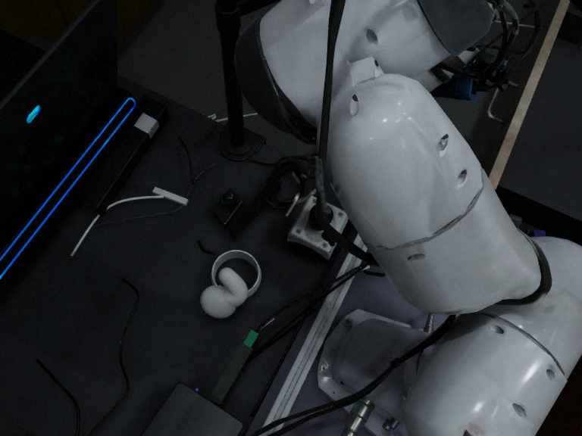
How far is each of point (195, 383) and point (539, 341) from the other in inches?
21.09

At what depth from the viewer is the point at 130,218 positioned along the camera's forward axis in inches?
37.59

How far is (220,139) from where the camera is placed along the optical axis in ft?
3.360

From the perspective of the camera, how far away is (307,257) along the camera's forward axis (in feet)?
3.113

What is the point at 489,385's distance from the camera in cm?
47.2

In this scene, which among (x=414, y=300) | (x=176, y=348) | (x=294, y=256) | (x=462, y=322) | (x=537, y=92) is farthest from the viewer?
(x=537, y=92)

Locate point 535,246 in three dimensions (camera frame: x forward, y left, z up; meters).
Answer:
(0.480, -0.208, -0.024)

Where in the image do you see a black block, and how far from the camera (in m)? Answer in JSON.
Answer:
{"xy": [229, 207], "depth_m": 0.950}

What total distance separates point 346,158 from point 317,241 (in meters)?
0.511

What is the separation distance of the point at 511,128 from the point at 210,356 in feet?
2.165

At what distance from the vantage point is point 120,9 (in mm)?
1956

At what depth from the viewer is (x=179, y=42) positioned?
2.170m

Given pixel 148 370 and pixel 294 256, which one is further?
pixel 294 256

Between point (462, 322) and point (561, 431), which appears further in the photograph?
point (561, 431)

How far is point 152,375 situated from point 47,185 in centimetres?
33.9

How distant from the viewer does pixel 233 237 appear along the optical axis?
936 millimetres

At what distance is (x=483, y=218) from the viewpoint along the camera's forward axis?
41.5 centimetres

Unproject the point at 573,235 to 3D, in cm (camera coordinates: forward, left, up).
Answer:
(100.8, -50.3, -3.0)

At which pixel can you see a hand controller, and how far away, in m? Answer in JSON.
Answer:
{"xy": [228, 299], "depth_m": 0.873}
